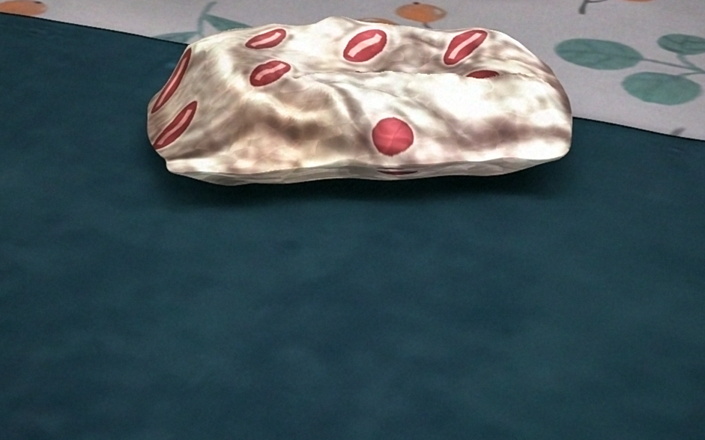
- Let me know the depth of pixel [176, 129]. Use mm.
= 788
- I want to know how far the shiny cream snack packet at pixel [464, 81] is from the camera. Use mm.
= 789
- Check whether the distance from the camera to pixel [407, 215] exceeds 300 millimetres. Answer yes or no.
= Yes.
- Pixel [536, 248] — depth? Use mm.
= 744
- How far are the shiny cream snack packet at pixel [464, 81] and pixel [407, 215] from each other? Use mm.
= 59
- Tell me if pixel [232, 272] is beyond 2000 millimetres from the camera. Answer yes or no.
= No.
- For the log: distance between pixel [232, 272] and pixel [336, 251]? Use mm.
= 38
